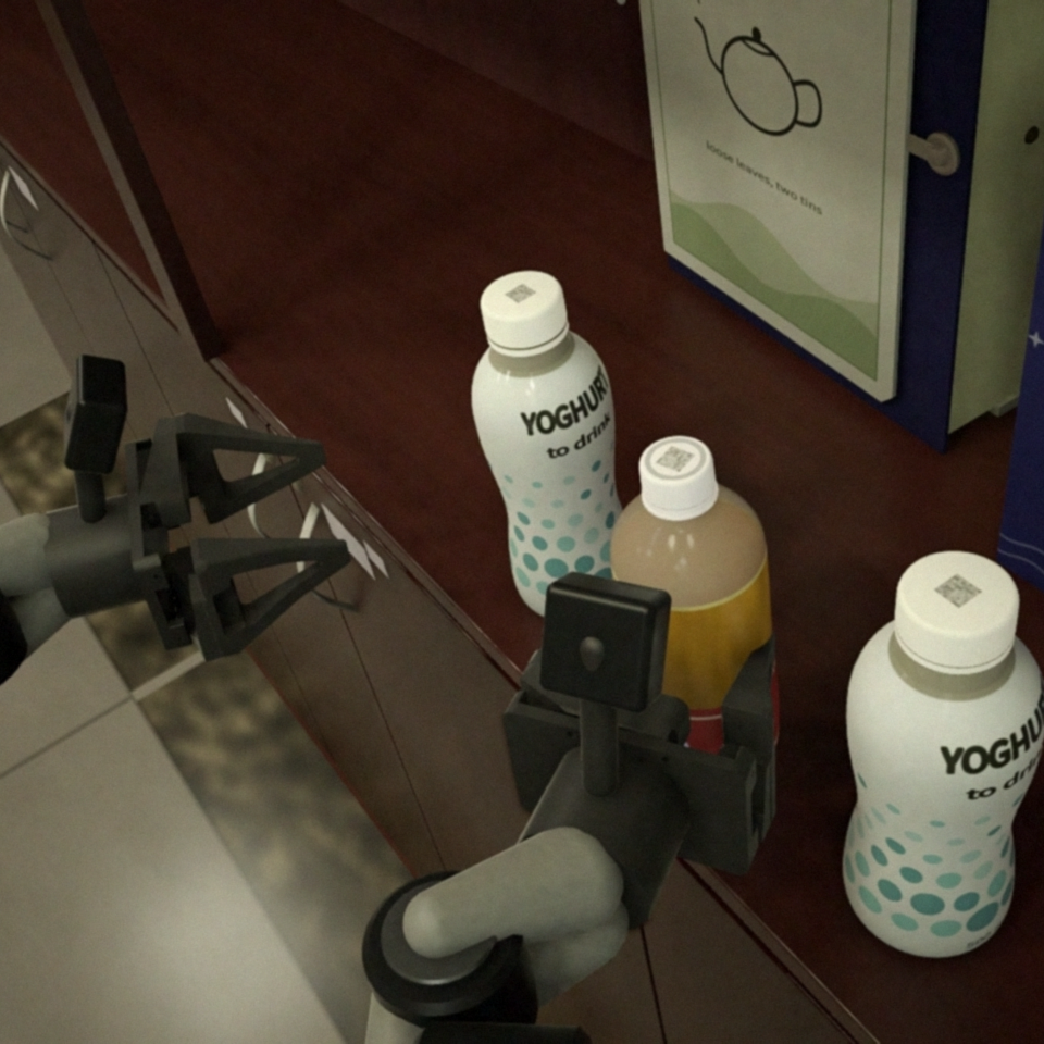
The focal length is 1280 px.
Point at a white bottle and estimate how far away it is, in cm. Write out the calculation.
Position in the image: (907, 850)
Endpoints: (856, 781), (1020, 802)
Span in pixels = sqrt((1020 - 856)^2 + (802 - 781)^2) = 165 px
Real span ≈ 5.9 cm
Distance = focal length * real span / span in pixels = 1280 * 5.9 / 165 = 45.8 cm
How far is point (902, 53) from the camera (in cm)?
62.0
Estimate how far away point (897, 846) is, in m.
0.505
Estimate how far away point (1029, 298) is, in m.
0.728
